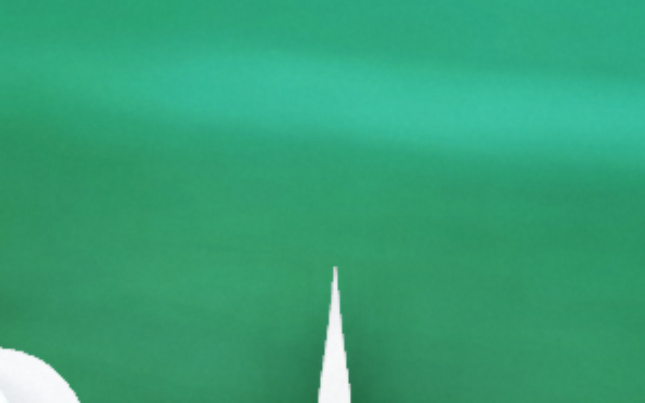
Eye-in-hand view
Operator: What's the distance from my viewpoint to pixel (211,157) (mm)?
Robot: Around 187 mm.
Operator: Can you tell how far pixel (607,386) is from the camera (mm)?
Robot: Around 174 mm.
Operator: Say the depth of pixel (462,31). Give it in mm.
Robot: Around 191 mm.
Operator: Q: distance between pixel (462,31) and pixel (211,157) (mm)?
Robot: Around 84 mm.
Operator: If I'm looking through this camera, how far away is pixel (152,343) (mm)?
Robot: Around 179 mm.
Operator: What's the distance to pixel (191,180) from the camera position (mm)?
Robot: Around 186 mm.
